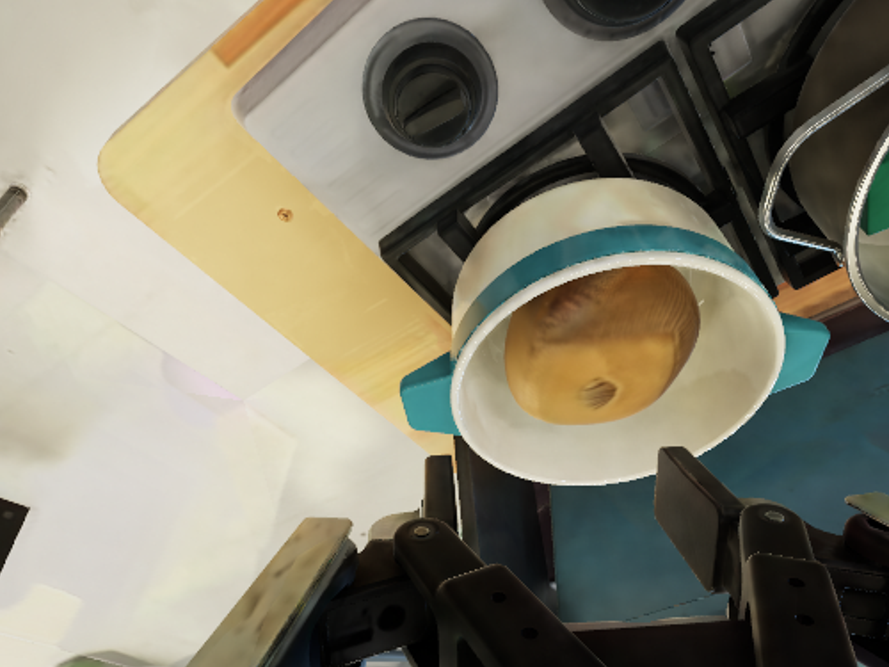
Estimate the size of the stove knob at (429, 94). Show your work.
Actual size ≈ 3.6 cm
Opposite edges: (382, 94), (481, 94)
Size in the image = 481 - 382 = 99 px
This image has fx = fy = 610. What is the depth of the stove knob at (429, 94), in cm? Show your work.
Depth = focal length * actual size / size in the image = 610 * 3.6 / 99 = 22.2 cm
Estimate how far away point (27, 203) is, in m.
0.87
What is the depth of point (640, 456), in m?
0.28
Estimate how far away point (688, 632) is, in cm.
9.6
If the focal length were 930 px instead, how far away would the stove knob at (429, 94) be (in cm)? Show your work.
Depth = focal length * actual size / size in the image = 930 * 3.6 / 99 = 33.8 cm
